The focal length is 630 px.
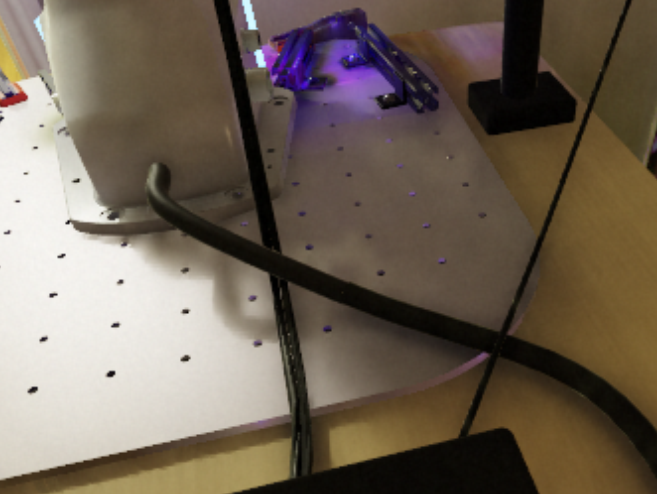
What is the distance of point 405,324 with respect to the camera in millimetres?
333

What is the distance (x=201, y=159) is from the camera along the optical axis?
1.474 feet

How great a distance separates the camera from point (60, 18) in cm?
46.9

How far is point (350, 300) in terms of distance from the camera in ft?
1.133

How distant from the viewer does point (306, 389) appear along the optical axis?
0.317 m

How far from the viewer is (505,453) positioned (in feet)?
0.586

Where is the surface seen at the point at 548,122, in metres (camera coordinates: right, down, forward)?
(0.180, -0.098, 0.508)

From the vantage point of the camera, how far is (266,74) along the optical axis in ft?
1.626

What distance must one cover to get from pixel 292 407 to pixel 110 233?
20.6 centimetres

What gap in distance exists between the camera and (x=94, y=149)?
0.446 metres

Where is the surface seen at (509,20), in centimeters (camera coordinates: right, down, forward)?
(13.7, -16.3, 48.5)

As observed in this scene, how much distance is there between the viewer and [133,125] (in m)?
0.438

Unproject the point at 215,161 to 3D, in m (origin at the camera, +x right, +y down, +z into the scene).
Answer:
(-0.069, -0.051, 0.452)
